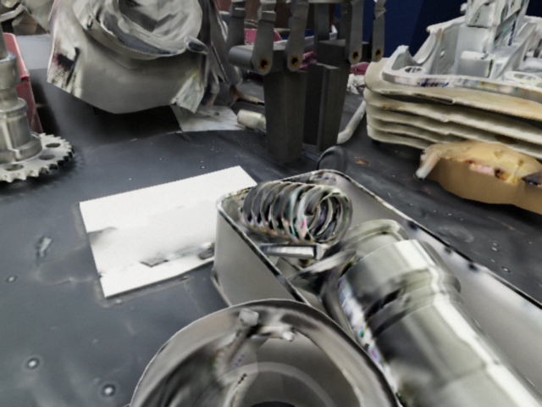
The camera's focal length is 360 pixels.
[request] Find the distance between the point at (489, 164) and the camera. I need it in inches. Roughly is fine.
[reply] 8
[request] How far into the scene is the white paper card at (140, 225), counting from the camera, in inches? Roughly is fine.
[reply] 7
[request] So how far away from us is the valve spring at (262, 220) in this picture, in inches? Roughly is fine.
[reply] 5
